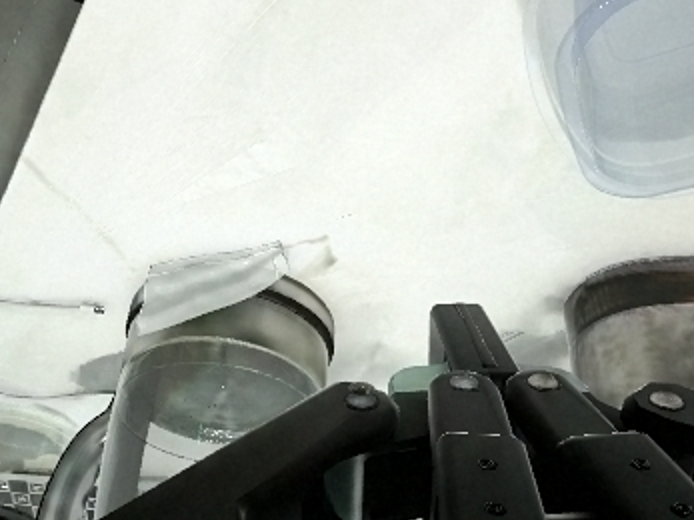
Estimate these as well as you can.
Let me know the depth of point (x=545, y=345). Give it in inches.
Point (x=545, y=345) sits about 22.1 inches away.

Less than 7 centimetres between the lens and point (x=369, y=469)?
no

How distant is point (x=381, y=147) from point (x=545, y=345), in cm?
Around 23.9 centimetres.

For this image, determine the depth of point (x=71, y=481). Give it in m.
Somewhere near 0.490 metres.

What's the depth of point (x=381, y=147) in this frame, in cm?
Depth: 41.2 centimetres.

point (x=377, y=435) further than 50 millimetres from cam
yes

